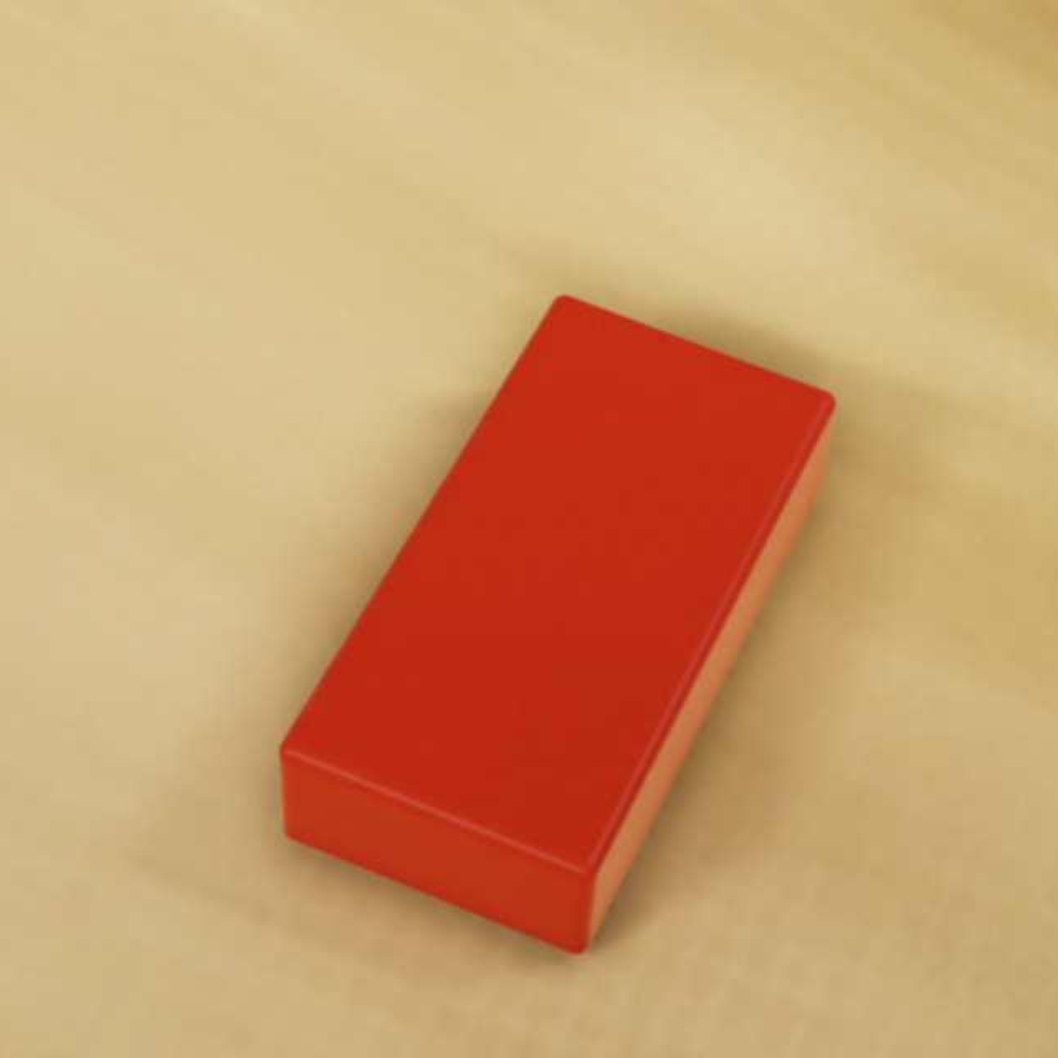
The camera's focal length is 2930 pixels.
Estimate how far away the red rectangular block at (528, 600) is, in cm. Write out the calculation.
Physical size ≈ 3.2 cm
Endpoints: (407, 539), (715, 694)
Apparent size = √((715 - 407)² + (694 - 539)²) = 345 px
Distance = focal length · physical size / apparent size = 2930 · 3.2 / 345 = 27.2 cm
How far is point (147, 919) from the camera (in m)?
0.257
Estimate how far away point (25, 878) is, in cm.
25.9
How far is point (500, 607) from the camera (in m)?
0.263
